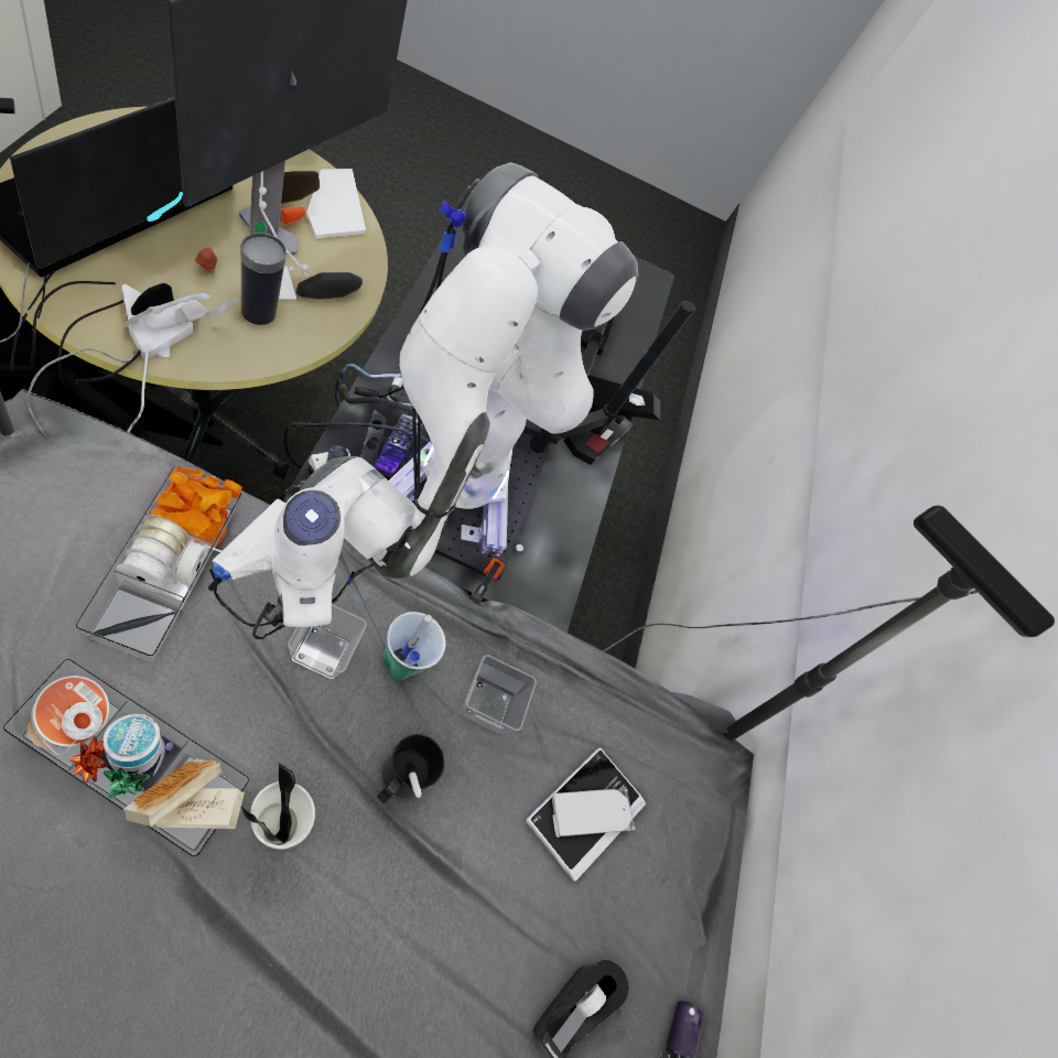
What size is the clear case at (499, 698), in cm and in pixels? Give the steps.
Real size ≈ 11.3 cm
Opposite edges: (486, 728), (513, 667)
Size in the image = √((513 − 486)² + (728 − 667)²) = 67 px
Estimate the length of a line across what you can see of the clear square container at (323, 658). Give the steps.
Real size ≈ 11.5 cm
Opposite edges: (310, 669), (339, 608)
Size in the image = √((339 − 310)² + (669 − 608)²) = 68 px
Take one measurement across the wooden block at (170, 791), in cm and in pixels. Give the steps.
Real size ≈ 13.5 cm
Opposite edges: (132, 820), (213, 760)
Size in the image = √((213 − 132)² + (820 − 760)²) = 101 px
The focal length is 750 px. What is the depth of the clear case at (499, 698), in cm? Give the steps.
Depth = focal length × real size / size in the image = 750 × 11.3 / 67 = 126.5 cm
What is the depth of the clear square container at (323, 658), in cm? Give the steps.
Depth = focal length × real size / size in the image = 750 × 11.5 / 68 = 126.8 cm
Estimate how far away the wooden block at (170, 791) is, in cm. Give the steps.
Depth = focal length × real size / size in the image = 750 × 13.5 / 101 = 100.2 cm
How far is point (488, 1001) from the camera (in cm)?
110.8
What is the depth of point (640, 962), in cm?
118.6
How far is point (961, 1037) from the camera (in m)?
0.787
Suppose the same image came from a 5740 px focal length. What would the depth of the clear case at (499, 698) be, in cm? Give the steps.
Depth = focal length × real size / size in the image = 5740 × 11.3 / 67 = 968.1 cm
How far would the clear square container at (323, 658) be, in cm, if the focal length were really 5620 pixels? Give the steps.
Depth = focal length × real size / size in the image = 5620 × 11.5 / 68 = 950.4 cm
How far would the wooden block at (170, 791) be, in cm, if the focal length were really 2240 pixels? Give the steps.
Depth = focal length × real size / size in the image = 2240 × 13.5 / 101 = 299.4 cm
